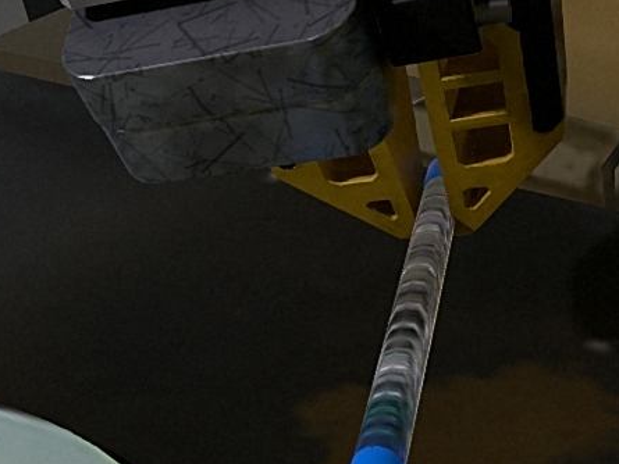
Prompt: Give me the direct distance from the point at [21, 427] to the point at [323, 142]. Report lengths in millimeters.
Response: distance from the point at [21, 427] to the point at [323, 142] is roughly 168 mm

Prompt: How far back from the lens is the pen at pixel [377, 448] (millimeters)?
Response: The scene depth at the pen at pixel [377, 448] is 185 mm.

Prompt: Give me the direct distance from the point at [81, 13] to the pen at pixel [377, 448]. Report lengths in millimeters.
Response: The actual distance between the point at [81, 13] and the pen at pixel [377, 448] is close to 77 mm.

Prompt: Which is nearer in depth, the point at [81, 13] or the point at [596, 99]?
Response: Out of the point at [81, 13] and the point at [596, 99], closest to the camera is the point at [81, 13].

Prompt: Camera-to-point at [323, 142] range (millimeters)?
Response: The camera sees the point at [323, 142] at a depth of 169 mm.

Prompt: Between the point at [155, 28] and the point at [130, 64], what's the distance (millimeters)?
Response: The actual distance between the point at [155, 28] and the point at [130, 64] is close to 7 mm.

